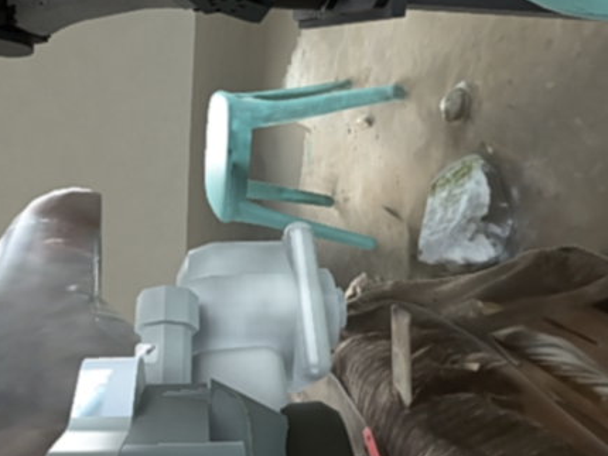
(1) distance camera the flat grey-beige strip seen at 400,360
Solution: 420 mm
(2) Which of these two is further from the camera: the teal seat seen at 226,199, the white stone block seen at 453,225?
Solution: The teal seat
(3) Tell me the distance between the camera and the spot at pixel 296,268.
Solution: 108 mm
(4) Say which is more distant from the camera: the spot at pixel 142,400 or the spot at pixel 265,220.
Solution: The spot at pixel 265,220
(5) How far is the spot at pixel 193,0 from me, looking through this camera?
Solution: 389 mm
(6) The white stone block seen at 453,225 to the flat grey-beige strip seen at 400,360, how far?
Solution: 471 mm
